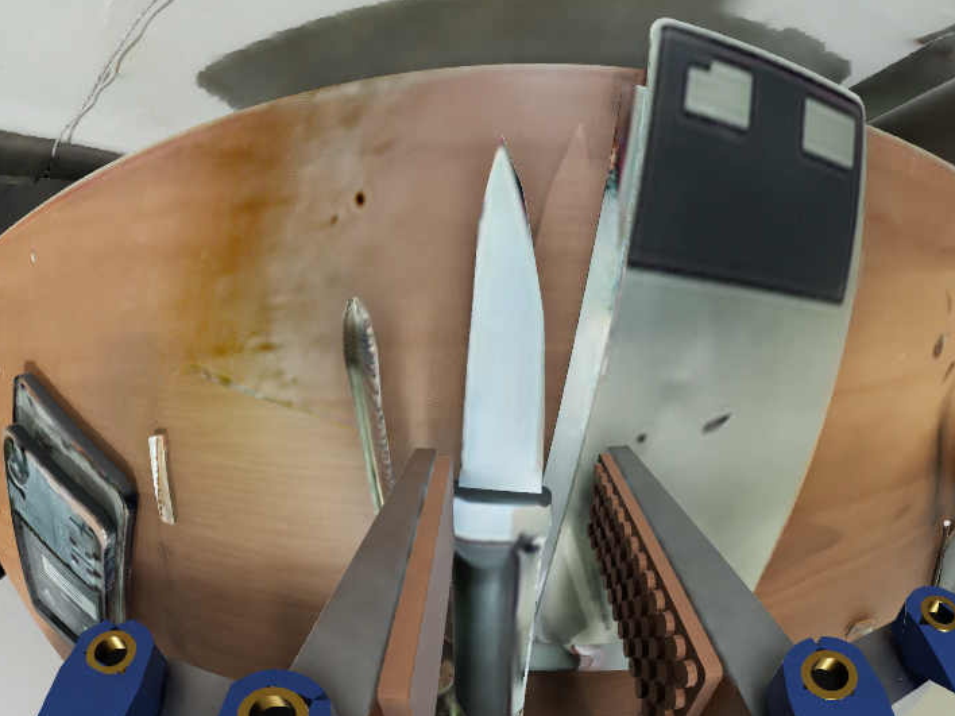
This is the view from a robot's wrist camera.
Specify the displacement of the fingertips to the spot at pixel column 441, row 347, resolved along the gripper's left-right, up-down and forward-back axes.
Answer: To touch the spot at pixel column 441, row 347, the robot must shift its gripper 0.6 inches left, 1.1 inches up and 0.5 inches forward.
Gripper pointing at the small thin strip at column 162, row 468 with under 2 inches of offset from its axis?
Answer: No.
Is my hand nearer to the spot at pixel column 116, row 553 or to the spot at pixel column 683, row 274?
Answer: For the spot at pixel column 116, row 553 versus the spot at pixel column 683, row 274, the item nearer the tool tip is the spot at pixel column 683, row 274.
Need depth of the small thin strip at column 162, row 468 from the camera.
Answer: Along the camera's viewing axis, the small thin strip at column 162, row 468 is 3.7 inches out.
